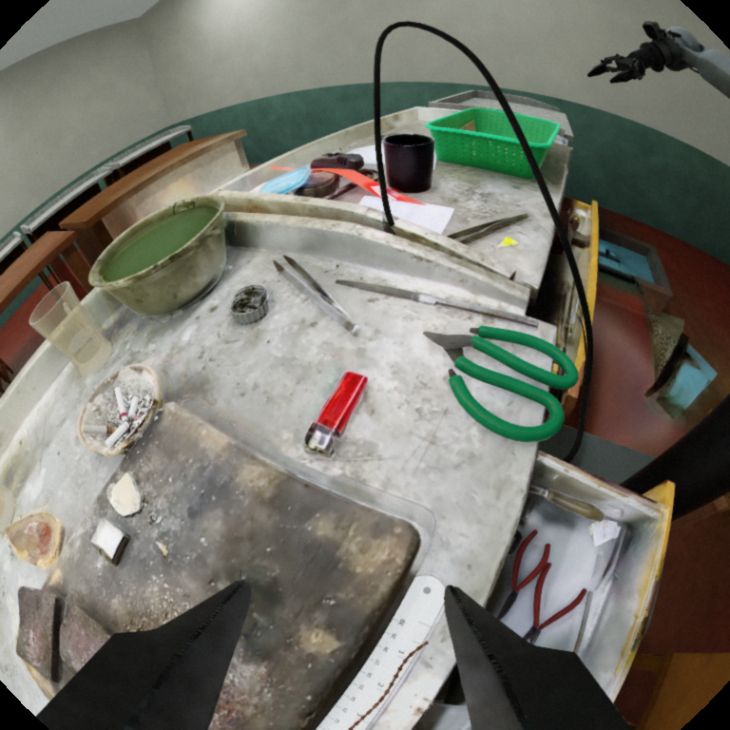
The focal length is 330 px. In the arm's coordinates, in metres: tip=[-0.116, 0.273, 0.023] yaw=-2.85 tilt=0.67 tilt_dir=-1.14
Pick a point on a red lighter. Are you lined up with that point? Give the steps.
Red lighter: at (342, 397)
Where the gripper would land if it went straight down: (377, 591)
Gap right in the image ≈ -0.026 m
Gap up in the image ≈ 0.138 m
Image right, in the arm's axes = (cos(yaw), sin(yaw)) = (cos(-2.85), sin(-2.85)) = (-0.958, -0.287)
Image up, in the arm's axes = (-sin(yaw), cos(yaw)) = (0.287, -0.958)
Move = gap right × image right + gap up × image up = -0.026 × (-0.958, -0.287) + 0.138 × (0.287, -0.958) = (0.065, -0.125) m
New position = tip + move = (-0.116, 0.273) + (0.065, -0.125) = (-0.051, 0.148) m
Distance to move = √(0.065² + (-0.125)²) = 0.141 m
Lined up (within 0.02 m)? 0.141 ≥ 0.02, so no
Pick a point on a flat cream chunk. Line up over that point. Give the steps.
Flat cream chunk: at (130, 501)
Where the gripper would land if it went straight down: (377, 591)
Gap right in the image ≈ -0.171 m
Gap up in the image ≈ 0.038 m
Image right, in the arm's axes = (cos(yaw), sin(yaw)) = (cos(-2.85), sin(-2.85)) = (-0.958, -0.287)
Image up, in the arm's axes = (-sin(yaw), cos(yaw)) = (0.287, -0.958)
Move = gap right × image right + gap up × image up = -0.171 × (-0.958, -0.287) + 0.038 × (0.287, -0.958) = (0.175, 0.013) m
New position = tip + move = (-0.116, 0.273) + (0.175, 0.013) = (0.059, 0.286) m
Distance to move = √(0.175² + 0.013²) = 0.175 m
Lined up already (within 0.02 m)? 0.175 ≥ 0.02, so no
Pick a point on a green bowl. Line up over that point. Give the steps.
Green bowl: at (169, 270)
Where the gripper would land if it went straight down: (377, 591)
Gap right in the image ≈ -0.211 m
Gap up in the image ≈ 0.266 m
Image right, in the arm's axes = (cos(yaw), sin(yaw)) = (cos(-2.85), sin(-2.85)) = (-0.958, -0.287)
Image up, in the arm's axes = (-sin(yaw), cos(yaw)) = (0.287, -0.958)
Move = gap right × image right + gap up × image up = -0.211 × (-0.958, -0.287) + 0.266 × (0.287, -0.958) = (0.278, -0.194) m
New position = tip + move = (-0.116, 0.273) + (0.278, -0.194) = (0.162, 0.079) m
Distance to move = √(0.278² + (-0.194)²) = 0.339 m
Lined up already (within 0.02 m)? 0.339 ≥ 0.02, so no
